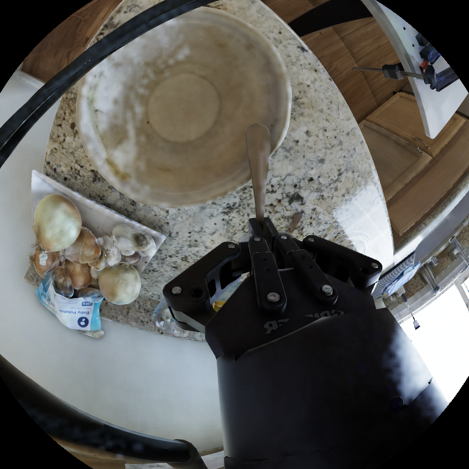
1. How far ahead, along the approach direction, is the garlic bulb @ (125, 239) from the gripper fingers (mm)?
That'd be 89 millimeters.
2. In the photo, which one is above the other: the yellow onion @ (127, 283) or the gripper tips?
In the photo, the gripper tips are above the yellow onion @ (127, 283).
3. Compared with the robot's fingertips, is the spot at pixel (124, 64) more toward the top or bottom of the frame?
The spot at pixel (124, 64) is closer to the top edge than the robot's fingertips.
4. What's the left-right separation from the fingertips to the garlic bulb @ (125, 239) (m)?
0.19 meters left to line up with the garlic bulb @ (125, 239).
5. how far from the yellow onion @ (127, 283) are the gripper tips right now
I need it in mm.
Around 271 millimeters, I'd say.
